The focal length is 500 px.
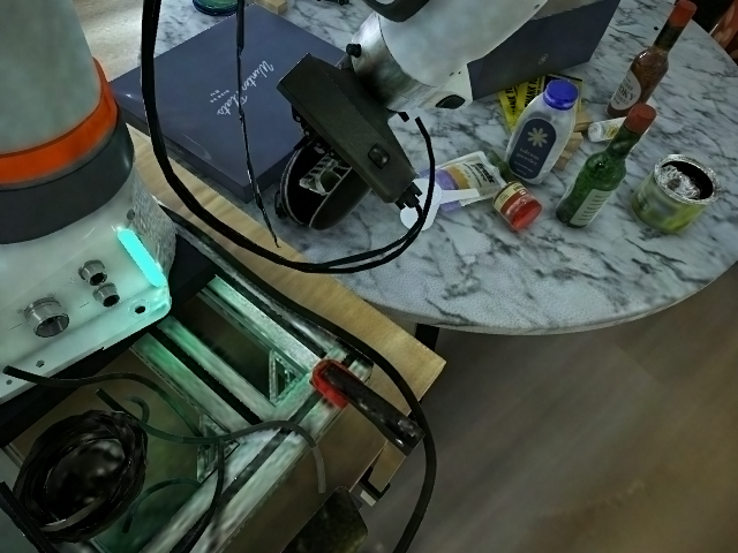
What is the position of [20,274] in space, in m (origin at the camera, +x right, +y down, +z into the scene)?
(-0.230, -0.001, 0.331)

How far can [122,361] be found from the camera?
454 millimetres

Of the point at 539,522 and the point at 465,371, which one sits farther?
the point at 465,371

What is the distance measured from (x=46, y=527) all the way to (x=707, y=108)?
103.0cm

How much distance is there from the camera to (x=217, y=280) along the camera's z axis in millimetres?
462

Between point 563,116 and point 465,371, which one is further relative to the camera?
point 465,371

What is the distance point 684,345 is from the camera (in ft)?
4.821

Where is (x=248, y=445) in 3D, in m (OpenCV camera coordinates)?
(-0.093, 0.130, 0.386)

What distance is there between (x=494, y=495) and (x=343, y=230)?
34.16 inches

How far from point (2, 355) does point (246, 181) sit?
328mm

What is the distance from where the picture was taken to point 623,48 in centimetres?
92.2

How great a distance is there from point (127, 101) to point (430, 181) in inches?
17.38

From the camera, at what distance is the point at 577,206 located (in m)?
0.635

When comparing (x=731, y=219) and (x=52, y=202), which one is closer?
(x=52, y=202)

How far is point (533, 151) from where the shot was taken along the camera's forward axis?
26.12 inches

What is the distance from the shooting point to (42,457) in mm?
303

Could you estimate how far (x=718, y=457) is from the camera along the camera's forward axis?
1.293 m

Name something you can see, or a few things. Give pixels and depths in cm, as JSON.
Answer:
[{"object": "round green can", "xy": [648, 209], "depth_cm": 67.0}, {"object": "small jar", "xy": [516, 198], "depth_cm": 62.9}, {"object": "white bottle", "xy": [543, 122], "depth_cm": 62.8}, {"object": "green bottle", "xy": [603, 183], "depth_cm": 59.3}, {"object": "brown sauce bottle", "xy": [642, 80], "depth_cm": 73.5}]
